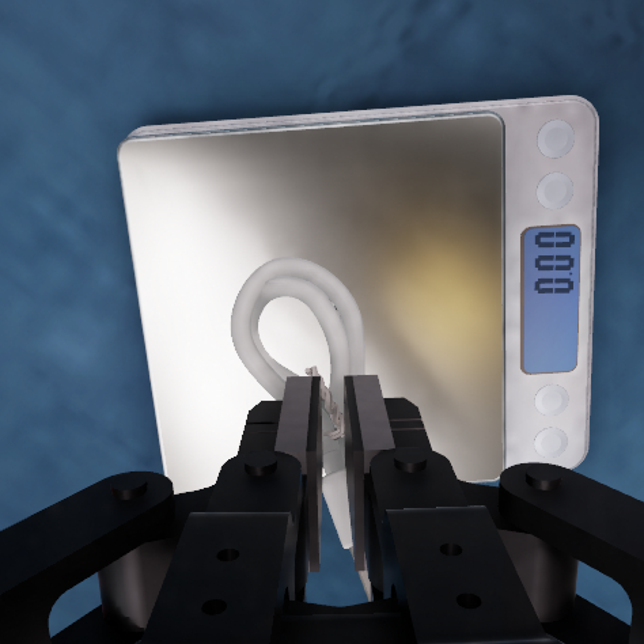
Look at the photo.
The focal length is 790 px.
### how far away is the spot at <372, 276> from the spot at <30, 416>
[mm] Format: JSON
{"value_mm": 112}

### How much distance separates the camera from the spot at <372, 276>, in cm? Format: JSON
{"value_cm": 20.3}

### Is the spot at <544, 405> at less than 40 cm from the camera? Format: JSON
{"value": true}

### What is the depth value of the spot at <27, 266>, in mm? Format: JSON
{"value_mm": 222}

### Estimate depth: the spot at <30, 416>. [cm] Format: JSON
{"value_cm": 23.5}

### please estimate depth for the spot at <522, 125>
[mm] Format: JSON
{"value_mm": 198}

